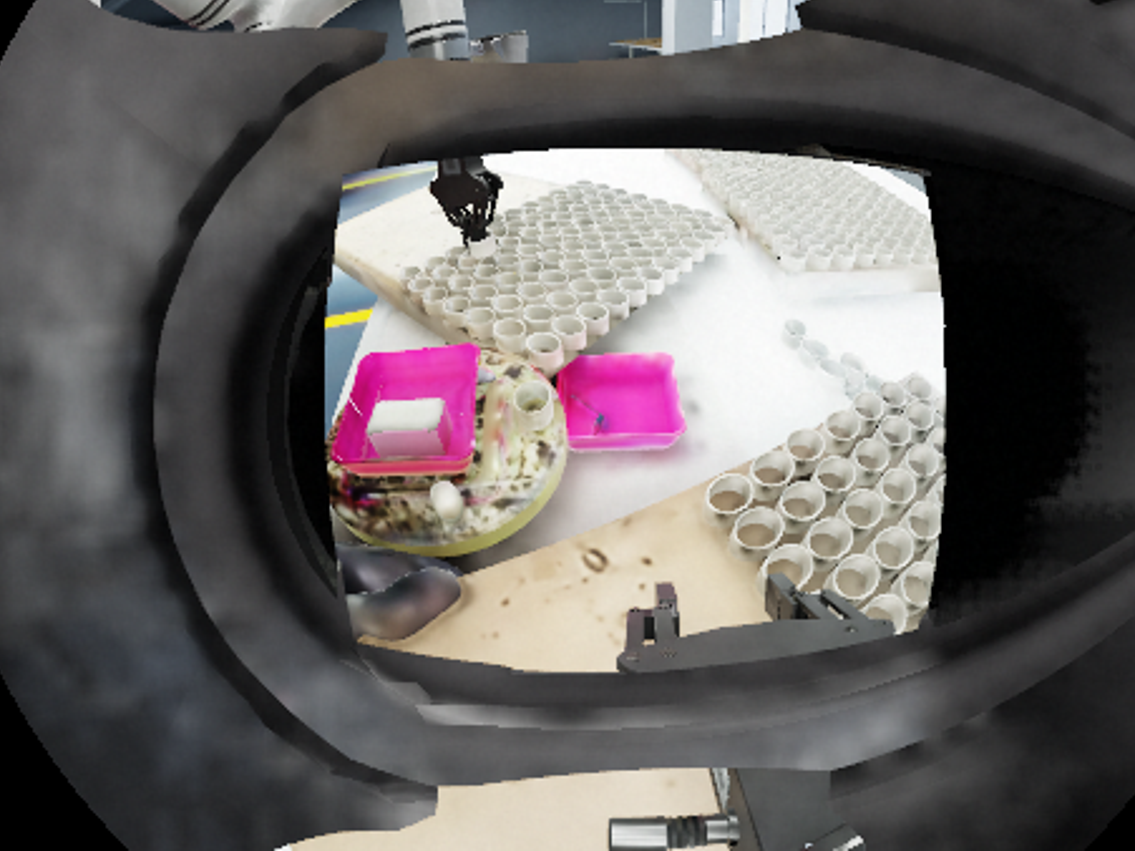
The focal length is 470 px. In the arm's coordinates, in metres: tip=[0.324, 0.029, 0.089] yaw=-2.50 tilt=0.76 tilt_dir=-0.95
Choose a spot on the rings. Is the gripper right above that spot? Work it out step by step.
Rings: pixel (549, 253)
Spot straight below the gripper: (699, 637)
Error right in the picture: about -0.121 m
Error up in the picture: about 0.425 m
Picture right, in the arm's axes = (cos(yaw), sin(yaw)) = (cos(-2.50), sin(-2.50)) = (-0.801, -0.598)
Picture up, in the arm's axes = (-sin(yaw), cos(yaw)) = (0.598, -0.801)
Move = error right * picture right + error up * picture up = -0.121 * (-0.801, -0.598) + 0.425 * (0.598, -0.801) = (0.351, -0.268) m
New position = tip + move = (0.324, 0.029) + (0.351, -0.268) = (0.675, -0.239) m
Distance to move = sqrt(0.351^2 + (-0.268)^2) = 0.442 m
Lined up (within 0.02 m)? 0.442 >= 0.02, so no
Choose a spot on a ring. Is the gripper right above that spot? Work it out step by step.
Ring: pixel (776, 527)
Spot straight below the gripper: (699, 637)
Error right in the picture: about 0.056 m
Error up in the picture: about 0.065 m
Picture right, in the arm's axes = (cos(yaw), sin(yaw)) = (cos(-2.50), sin(-2.50)) = (-0.801, -0.598)
Picture up, in the arm's axes = (-sin(yaw), cos(yaw)) = (0.598, -0.801)
Move = error right * picture right + error up * picture up = 0.056 * (-0.801, -0.598) + 0.065 * (0.598, -0.801) = (-0.006, -0.086) m
New position = tip + move = (0.324, 0.029) + (-0.006, -0.086) = (0.318, -0.057) m
Distance to move = sqrt((-0.006)^2 + (-0.086)^2) = 0.086 m
Lined up (within 0.02 m)? 0.086 >= 0.02, so no
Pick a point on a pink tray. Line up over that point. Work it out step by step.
Pink tray: pixel (459, 378)
Spot straight below the gripper: (699, 637)
Error right in the picture: about -0.169 m
Error up in the picture: about 0.191 m
Picture right, in the arm's axes = (cos(yaw), sin(yaw)) = (cos(-2.50), sin(-2.50)) = (-0.801, -0.598)
Picture up, in the arm's axes = (-sin(yaw), cos(yaw)) = (0.598, -0.801)
Move = error right * picture right + error up * picture up = -0.169 * (-0.801, -0.598) + 0.191 * (0.598, -0.801) = (0.250, -0.052) m
New position = tip + move = (0.324, 0.029) + (0.250, -0.052) = (0.574, -0.023) m
Distance to move = sqrt(0.250^2 + (-0.052)^2) = 0.255 m
Lined up before the move (within 0.02 m)? 0.255 >= 0.02, so no
